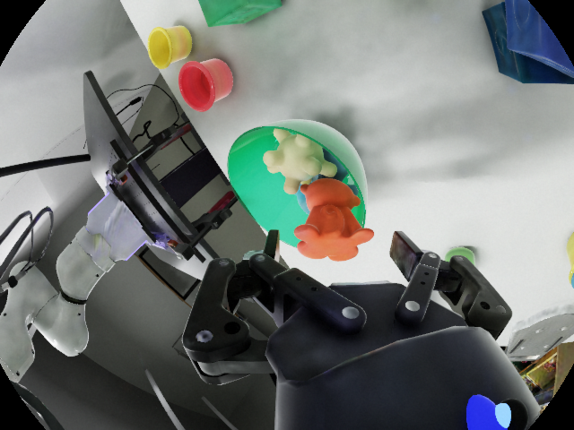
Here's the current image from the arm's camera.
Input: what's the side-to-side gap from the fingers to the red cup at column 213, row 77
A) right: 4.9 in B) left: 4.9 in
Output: B
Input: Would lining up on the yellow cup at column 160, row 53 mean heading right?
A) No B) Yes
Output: A
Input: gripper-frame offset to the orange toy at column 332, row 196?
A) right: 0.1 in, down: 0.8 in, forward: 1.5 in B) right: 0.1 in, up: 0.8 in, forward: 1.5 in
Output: B
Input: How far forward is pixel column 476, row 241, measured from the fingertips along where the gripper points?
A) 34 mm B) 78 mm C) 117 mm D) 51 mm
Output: A
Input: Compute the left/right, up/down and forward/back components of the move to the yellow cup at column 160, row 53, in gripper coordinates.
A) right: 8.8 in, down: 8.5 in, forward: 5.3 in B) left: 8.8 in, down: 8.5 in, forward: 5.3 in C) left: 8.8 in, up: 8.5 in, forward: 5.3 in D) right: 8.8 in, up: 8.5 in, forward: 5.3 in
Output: C
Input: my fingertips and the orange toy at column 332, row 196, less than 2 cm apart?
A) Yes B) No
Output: B
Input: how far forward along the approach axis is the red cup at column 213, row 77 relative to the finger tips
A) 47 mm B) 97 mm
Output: B
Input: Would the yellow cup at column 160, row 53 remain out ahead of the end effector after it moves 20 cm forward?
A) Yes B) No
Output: B
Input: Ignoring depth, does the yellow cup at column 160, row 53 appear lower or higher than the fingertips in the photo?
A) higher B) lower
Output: A
